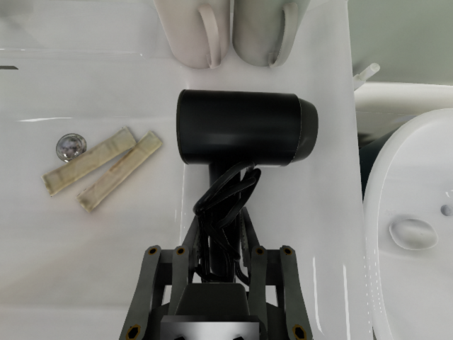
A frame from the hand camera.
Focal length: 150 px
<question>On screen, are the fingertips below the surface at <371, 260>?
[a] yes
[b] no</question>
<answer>[b] no</answer>
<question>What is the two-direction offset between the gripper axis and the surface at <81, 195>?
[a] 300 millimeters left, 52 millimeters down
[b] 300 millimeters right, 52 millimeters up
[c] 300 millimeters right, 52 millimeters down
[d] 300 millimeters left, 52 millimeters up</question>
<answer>[a] 300 millimeters left, 52 millimeters down</answer>
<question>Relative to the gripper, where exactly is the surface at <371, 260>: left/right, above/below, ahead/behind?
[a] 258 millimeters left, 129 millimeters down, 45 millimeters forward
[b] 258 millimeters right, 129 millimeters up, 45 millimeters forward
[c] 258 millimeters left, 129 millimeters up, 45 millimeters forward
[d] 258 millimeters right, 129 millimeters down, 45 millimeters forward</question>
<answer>[d] 258 millimeters right, 129 millimeters down, 45 millimeters forward</answer>
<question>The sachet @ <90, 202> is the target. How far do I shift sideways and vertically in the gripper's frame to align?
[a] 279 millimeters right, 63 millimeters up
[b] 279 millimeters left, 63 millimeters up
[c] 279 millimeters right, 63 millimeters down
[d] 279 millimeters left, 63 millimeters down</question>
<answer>[d] 279 millimeters left, 63 millimeters down</answer>
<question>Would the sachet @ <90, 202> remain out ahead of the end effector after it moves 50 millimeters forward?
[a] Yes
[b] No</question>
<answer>[a] Yes</answer>
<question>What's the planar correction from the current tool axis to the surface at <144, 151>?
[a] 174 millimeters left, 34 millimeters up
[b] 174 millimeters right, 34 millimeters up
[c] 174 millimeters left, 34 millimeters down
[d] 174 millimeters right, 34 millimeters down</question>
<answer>[a] 174 millimeters left, 34 millimeters up</answer>
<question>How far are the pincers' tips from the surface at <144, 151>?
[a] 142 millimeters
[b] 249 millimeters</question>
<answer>[b] 249 millimeters</answer>
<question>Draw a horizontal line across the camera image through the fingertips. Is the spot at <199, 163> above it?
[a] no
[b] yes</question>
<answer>[b] yes</answer>
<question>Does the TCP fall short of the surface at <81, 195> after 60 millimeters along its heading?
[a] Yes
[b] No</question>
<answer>[a] Yes</answer>
